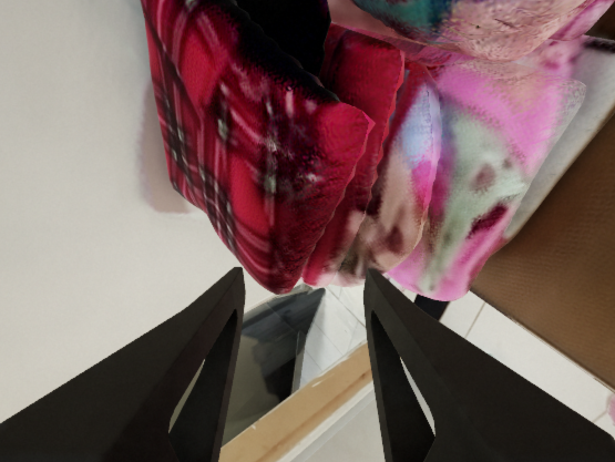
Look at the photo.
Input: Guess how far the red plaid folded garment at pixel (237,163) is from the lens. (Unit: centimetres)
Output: 14.4 centimetres
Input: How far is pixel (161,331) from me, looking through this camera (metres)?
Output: 0.070 metres
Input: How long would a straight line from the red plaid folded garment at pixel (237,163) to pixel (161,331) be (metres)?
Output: 0.090 metres
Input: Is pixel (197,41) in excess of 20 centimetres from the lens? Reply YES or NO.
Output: NO
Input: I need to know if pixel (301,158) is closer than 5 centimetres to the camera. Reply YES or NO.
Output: NO
